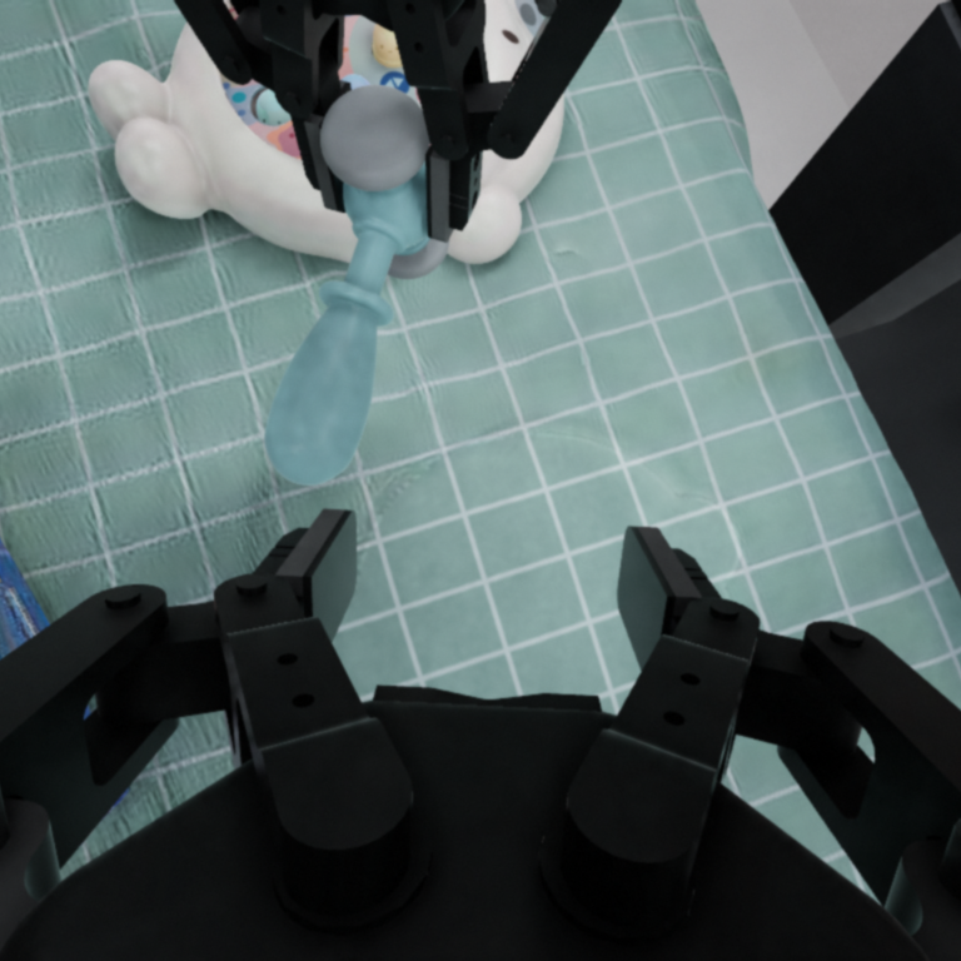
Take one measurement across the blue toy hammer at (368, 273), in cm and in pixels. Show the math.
Physical size ≈ 12.4 cm
Edge pixels: (330, 479), (402, 91)
Size in pixels = √((402 - 330)² + (479 - 91)²) = 395 px
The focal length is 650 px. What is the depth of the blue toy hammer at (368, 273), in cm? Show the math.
Distance from the camera = focal length × physical size / size in pixels = 650 × 12.4 / 395 = 20.4 cm
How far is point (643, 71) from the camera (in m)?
0.41
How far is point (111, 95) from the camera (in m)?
0.33
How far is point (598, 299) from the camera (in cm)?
38.3
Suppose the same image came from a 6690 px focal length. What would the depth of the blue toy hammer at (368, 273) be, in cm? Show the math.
Distance from the camera = focal length × physical size / size in pixels = 6690 × 12.4 / 395 = 210.0 cm
